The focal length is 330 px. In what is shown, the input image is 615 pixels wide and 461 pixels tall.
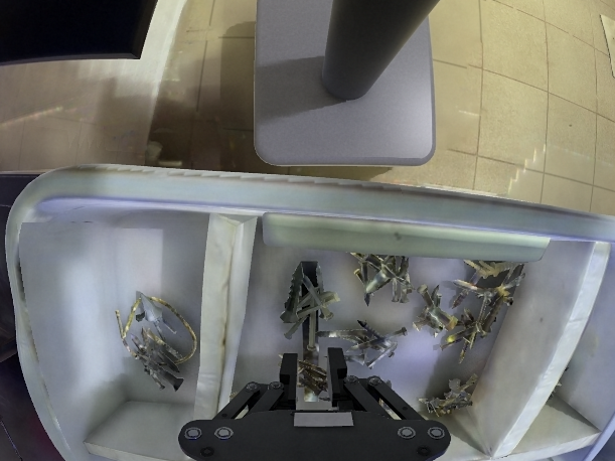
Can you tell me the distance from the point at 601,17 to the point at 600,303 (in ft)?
6.028

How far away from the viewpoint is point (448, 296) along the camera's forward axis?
0.171 m

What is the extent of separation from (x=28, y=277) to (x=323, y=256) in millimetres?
148

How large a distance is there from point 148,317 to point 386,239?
0.431 ft

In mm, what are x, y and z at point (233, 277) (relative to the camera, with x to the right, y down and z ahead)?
(-28, 18, 121)

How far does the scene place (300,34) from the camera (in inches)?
29.40

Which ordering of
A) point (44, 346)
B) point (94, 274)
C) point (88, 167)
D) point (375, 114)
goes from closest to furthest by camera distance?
point (88, 167) < point (44, 346) < point (94, 274) < point (375, 114)

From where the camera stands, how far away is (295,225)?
115 mm

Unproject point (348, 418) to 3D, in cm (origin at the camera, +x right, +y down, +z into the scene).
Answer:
(1.4, 6.5, 10.1)

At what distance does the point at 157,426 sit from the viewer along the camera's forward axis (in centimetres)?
16.8

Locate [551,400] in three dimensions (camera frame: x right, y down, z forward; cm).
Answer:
(19.0, 13.3, 18.4)

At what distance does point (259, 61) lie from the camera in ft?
2.499

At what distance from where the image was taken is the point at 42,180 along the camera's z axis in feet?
0.323

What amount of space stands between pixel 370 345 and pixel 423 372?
0.046 metres

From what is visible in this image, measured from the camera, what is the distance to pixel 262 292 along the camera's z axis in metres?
0.171

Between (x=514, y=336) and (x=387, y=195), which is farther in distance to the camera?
(x=514, y=336)

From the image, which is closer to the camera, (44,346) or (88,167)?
(88,167)

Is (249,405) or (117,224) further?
(117,224)

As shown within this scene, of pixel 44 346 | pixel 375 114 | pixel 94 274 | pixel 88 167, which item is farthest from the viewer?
pixel 375 114

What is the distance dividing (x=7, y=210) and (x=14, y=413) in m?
0.231

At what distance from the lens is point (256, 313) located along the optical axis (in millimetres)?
174

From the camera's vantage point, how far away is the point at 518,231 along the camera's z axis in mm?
104

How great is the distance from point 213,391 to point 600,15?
6.694ft
